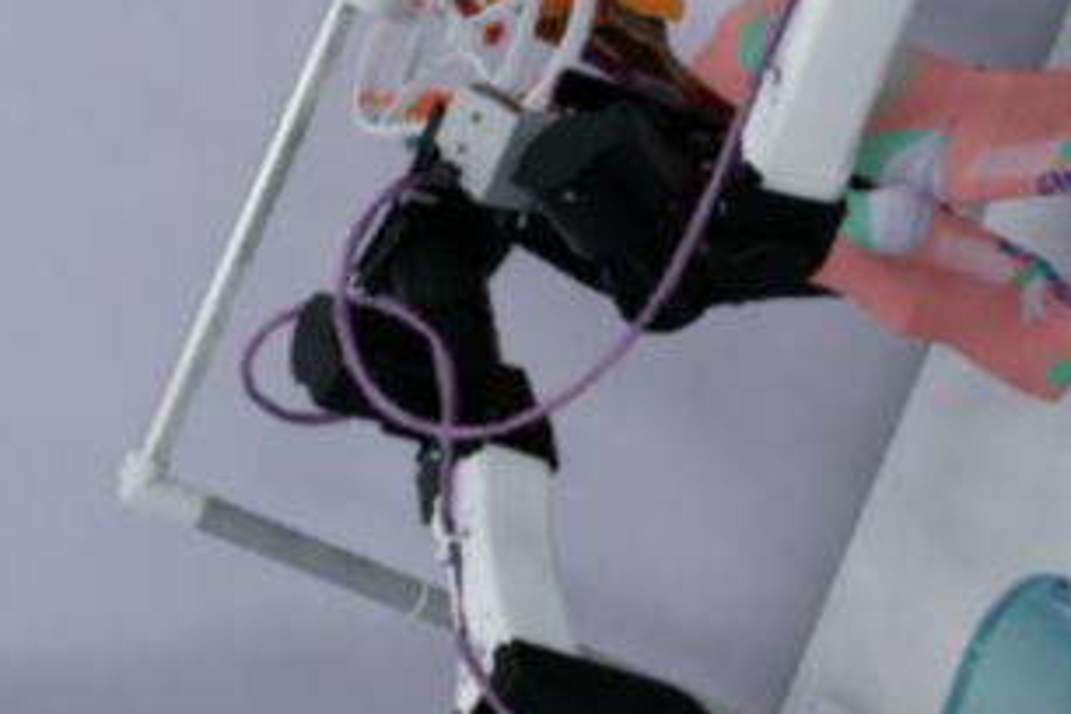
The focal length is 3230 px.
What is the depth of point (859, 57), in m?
1.675
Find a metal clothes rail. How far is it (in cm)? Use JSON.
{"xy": [166, 418], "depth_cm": 203.1}
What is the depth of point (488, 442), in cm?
185.1
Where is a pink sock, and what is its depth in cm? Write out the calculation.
Location: (988, 320)
Edge pixels: (937, 342), (993, 234)
Size in the image = √((993 - 937)² + (342 - 234)²) = 122 px
Physical size ≈ 8.2 cm
Depth = focal length × physical size / size in the image = 3230 × 8.2 / 122 = 217.1 cm
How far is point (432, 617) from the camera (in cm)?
209.5
